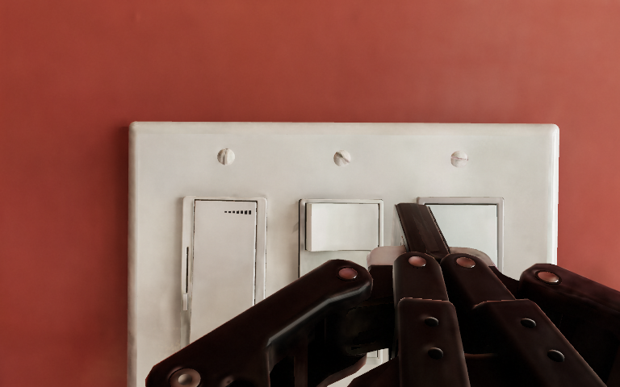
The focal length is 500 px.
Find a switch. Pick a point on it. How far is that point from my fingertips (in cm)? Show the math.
Where the fingertips would meet: at (408, 227), depth ≈ 17.3 cm
Switch: at (349, 222), depth ≈ 19.4 cm
Forward = object depth - fingertip depth = 19.4 - 17.3 = 2.1 cm
Right of the fingertips ≈ -1.9 cm
Down from the fingertips ≈ -0.1 cm
Distance = sqrt(forward^2 + right^2 + down^2) = sqrt(2.1^2 + (-1.9)^2 + (-0.1)^2) = 2.8 cm
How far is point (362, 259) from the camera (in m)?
0.193
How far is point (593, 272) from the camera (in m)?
0.200
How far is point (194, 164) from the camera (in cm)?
19.7
